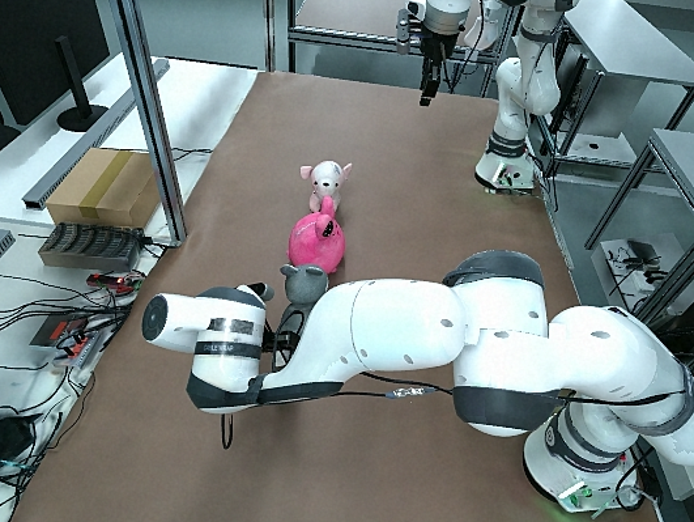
Input: How far is the pink toy at pixel (311, 246) from me, looking through this camera? No need to be exact. Tell me briefly.
Output: Depth: 1.2 meters.
Input: What is the distance between the carton at pixel (115, 173) and the pink toy at pixel (311, 246), measured point to point? No need to be exact. Answer in a sentence.
Output: They're about 0.7 meters apart.
Input: Is the camera closer to the carton at pixel (115, 173) than to the surface at (33, 335)? (yes/no)
Output: No.
